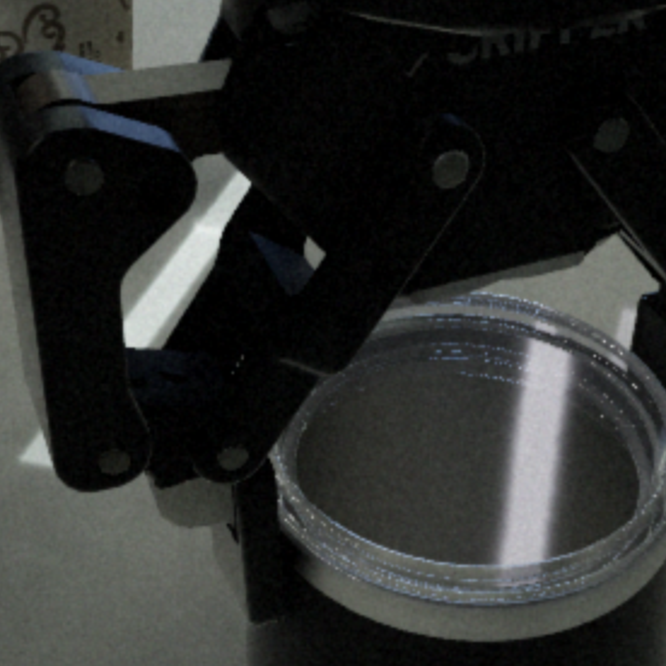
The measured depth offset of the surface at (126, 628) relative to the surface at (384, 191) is 21.5cm.
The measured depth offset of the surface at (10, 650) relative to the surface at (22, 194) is 22.6cm.
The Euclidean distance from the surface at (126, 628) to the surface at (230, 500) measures 19.7cm.
